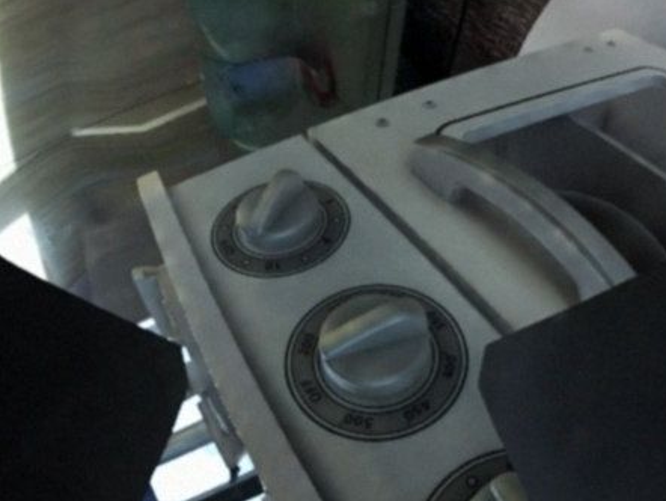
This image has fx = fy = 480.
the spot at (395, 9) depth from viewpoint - 1398 millimeters
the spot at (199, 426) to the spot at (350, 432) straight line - 313 millimeters
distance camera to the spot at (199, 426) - 403 millimeters
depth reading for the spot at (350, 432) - 135 millimeters
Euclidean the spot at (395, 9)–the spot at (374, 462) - 1524 millimeters
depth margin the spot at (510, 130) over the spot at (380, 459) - 118 millimeters
